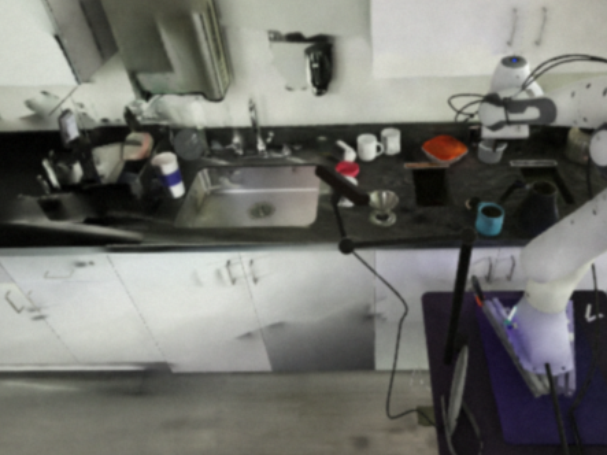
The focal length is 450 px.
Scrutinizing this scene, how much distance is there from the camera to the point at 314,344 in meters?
1.98

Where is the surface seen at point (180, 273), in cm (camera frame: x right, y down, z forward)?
(-44.7, 16.6, 173.0)

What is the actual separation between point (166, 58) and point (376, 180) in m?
0.87

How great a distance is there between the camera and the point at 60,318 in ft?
6.53

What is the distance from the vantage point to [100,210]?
171.0 centimetres

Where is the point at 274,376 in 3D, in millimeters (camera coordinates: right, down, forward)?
(-126, 688, 2152)

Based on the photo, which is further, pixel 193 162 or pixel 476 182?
pixel 193 162

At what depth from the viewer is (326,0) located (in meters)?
1.58

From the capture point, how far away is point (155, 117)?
1.99 metres

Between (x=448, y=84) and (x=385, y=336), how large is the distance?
1079mm

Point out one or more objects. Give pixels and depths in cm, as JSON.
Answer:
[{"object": "door", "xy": [321, 295], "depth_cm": 175.0}, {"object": "kettle", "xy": [539, 219], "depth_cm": 139.9}]

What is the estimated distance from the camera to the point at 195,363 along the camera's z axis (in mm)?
2159

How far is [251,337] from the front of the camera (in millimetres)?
1982

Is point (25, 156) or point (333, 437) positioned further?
point (25, 156)

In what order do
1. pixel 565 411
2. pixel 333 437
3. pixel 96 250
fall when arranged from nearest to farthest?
1. pixel 565 411
2. pixel 96 250
3. pixel 333 437

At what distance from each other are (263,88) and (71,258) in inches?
37.59

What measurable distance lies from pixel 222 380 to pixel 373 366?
702 mm

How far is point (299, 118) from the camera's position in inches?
75.65
